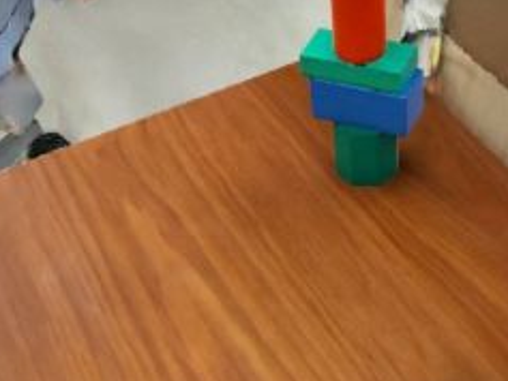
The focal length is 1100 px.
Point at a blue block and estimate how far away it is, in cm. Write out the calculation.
Position in the image: (399, 112)
Edges: (313, 110), (424, 101)
Span in pixels = √((424 - 313)² + (110 - 101)²) = 111 px
True span ≈ 6.5 cm
Depth = focal length · true span / span in pixels = 1100 · 6.5 / 111 = 64.4 cm
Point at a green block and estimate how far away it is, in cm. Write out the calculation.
Position in the image: (359, 153)
Edges: (334, 154), (398, 154)
Span in pixels = 398 - 334 = 64 px
True span ≈ 3.8 cm
Depth = focal length · true span / span in pixels = 1100 · 3.8 / 64 = 65.3 cm
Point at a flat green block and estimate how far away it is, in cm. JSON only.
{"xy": [371, 73], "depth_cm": 61.3}
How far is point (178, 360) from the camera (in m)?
0.59
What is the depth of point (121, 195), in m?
0.69
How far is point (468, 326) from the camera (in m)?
0.59
